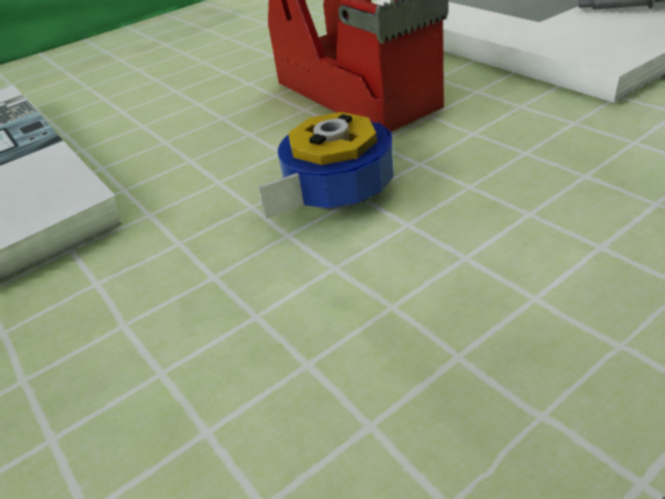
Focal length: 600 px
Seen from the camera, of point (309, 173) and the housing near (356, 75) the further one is the housing near (356, 75).
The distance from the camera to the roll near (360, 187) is 12.2 inches.
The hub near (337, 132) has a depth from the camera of 12.5 inches.
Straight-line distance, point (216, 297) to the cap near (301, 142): 3.8 inches.
